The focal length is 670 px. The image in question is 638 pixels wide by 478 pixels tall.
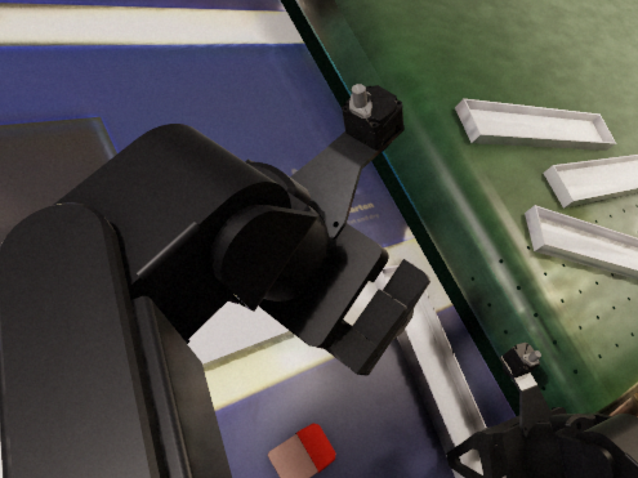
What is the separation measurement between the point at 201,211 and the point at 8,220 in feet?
1.347

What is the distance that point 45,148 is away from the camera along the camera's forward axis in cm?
66.8

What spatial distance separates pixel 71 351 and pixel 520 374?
0.496 m

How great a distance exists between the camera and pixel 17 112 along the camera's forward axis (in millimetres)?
673

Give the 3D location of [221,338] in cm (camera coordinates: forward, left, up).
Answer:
(63.3, 8.8, -9.1)

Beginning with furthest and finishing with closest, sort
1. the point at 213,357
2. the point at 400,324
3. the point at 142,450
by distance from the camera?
1. the point at 213,357
2. the point at 400,324
3. the point at 142,450

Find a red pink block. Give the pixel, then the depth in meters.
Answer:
(302,463), 0.625 meters

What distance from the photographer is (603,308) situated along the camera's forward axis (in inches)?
30.62

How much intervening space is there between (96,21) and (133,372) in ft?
2.125

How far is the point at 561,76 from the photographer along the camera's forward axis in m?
1.020

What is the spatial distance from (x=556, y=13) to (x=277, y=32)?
1.723 ft

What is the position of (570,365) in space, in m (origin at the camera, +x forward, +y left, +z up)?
(0.717, -0.278, -0.140)

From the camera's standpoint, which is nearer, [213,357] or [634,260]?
[213,357]

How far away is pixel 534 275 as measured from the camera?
2.458 feet

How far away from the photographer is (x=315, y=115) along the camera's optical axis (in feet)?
2.865

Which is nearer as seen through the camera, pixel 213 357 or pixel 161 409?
pixel 161 409

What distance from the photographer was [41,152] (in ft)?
2.179

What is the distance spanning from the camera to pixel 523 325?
2.419ft
